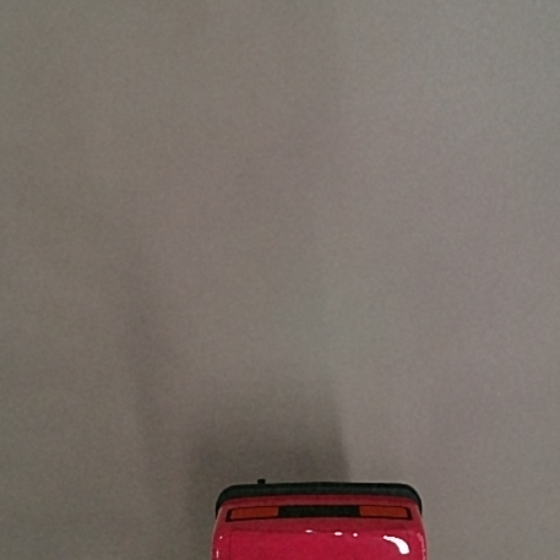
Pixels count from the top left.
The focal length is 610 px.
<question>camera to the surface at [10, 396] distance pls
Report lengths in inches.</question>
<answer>approx. 7.6in</answer>
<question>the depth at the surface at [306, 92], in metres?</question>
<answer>approx. 0.177m</answer>
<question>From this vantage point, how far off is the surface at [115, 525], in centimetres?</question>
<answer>approx. 19.2cm</answer>
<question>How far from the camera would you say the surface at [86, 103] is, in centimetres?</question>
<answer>approx. 18.3cm</answer>
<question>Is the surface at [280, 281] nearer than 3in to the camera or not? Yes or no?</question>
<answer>no</answer>
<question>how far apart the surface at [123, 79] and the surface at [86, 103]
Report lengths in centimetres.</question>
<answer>approx. 1.3cm</answer>
